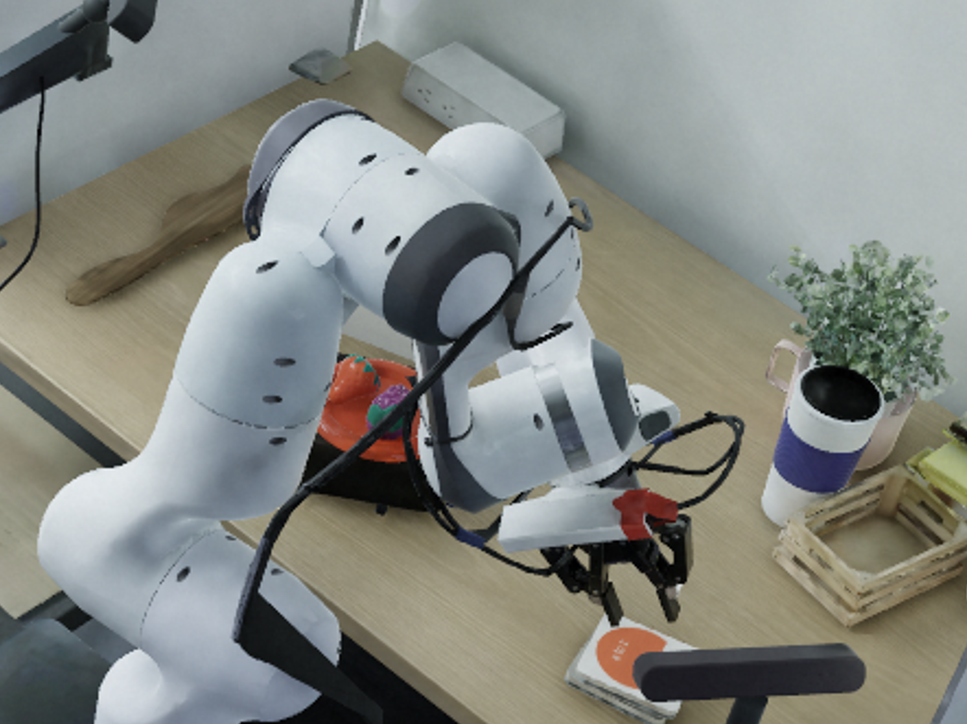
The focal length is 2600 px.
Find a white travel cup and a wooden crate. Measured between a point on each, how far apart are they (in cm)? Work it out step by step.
White travel cup: pixel (793, 477), depth ≈ 256.4 cm
Wooden crate: pixel (876, 561), depth ≈ 259.2 cm
Offset across the image ≈ 12.1 cm
Depth offset = 259.2 - 256.4 = 2.8 cm
Distance = √(offset across the image² + depth offset²) = √(12.1² + 2.8²) = 12.4 cm
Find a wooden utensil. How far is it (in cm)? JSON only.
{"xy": [195, 208], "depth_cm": 283.8}
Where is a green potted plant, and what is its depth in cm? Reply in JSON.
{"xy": [865, 276], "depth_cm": 262.8}
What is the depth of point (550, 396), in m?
2.122
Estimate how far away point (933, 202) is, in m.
2.728
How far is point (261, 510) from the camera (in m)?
1.856
